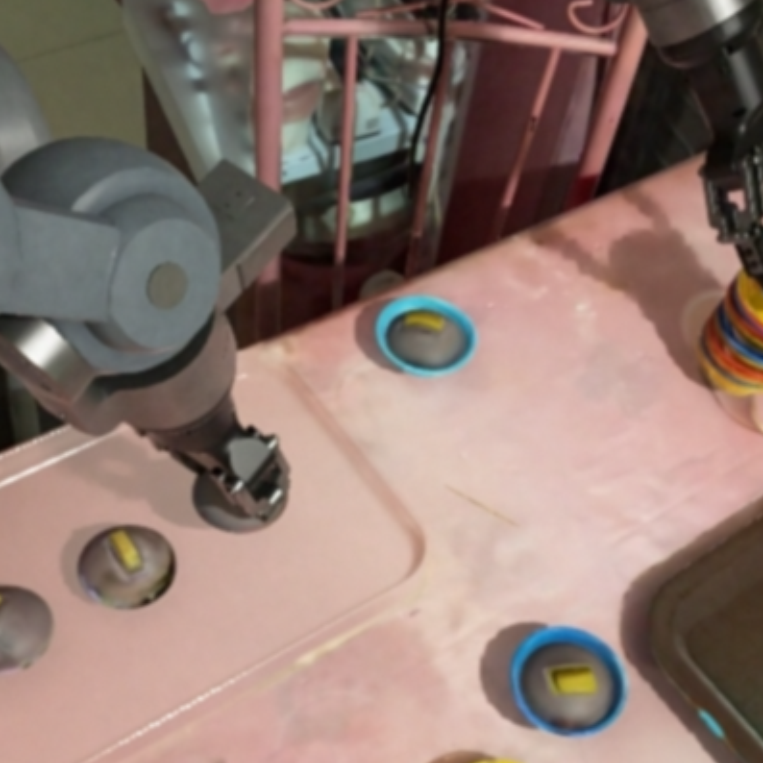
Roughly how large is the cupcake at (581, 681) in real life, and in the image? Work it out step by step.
Physical size ≈ 7.6 cm
Opposite edges: (511, 681), (626, 681)
Apparent size = 626 − 511 = 115 px
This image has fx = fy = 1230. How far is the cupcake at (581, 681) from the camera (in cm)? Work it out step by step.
Depth = focal length × physical size / apparent size = 1230 × 7.6 / 115 = 81.3 cm
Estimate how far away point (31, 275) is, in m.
0.44
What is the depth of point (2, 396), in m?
1.08
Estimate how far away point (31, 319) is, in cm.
47.8
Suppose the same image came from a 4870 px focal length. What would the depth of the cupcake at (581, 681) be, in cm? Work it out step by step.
Depth = focal length × physical size / apparent size = 4870 × 7.6 / 115 = 321.8 cm
